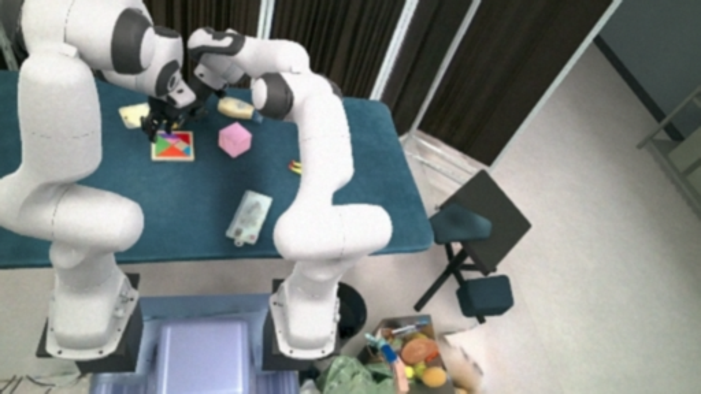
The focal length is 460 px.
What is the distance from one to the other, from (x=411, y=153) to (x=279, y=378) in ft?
5.665

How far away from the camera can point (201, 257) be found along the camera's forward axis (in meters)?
1.242

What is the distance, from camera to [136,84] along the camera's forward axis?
1086 mm

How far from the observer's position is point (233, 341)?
42.82 inches

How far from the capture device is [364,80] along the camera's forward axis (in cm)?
205.6

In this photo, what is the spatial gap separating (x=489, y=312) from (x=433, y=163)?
99.3 cm

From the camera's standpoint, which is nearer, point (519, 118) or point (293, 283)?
point (293, 283)

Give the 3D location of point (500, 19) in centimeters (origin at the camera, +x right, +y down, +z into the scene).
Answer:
(68.8, -81.3, 210.8)

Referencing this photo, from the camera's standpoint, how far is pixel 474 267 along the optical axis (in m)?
2.315

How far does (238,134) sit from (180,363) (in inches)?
28.01

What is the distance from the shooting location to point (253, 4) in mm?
1820

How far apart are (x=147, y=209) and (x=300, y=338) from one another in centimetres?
56.7

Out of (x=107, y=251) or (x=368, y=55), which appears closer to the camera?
(x=107, y=251)

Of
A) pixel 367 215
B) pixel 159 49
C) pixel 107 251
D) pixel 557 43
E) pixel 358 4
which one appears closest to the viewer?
pixel 107 251

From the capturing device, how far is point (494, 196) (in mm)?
2119

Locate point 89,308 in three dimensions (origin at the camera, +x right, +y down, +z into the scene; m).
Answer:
(-0.552, 0.236, 0.973)

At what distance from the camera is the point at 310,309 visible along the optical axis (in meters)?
1.098
